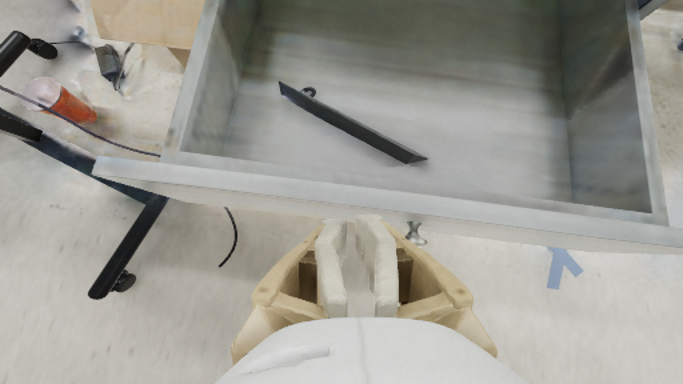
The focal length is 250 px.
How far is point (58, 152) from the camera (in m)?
0.63
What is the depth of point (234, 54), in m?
0.34
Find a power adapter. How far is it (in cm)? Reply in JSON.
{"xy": [112, 63], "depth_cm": 74.4}
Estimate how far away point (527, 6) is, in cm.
41.8
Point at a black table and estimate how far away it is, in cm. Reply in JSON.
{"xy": [127, 250], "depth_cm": 58.6}
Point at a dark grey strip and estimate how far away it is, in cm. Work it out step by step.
Pixel: (342, 123)
Opposite edges: (278, 81), (416, 161)
Size in the image = √((416 - 278)² + (161 - 81)²) = 160 px
Real size ≈ 21.3 cm
Distance from the camera = focal length · real size / size in the image = 250 · 21.3 / 160 = 33.3 cm
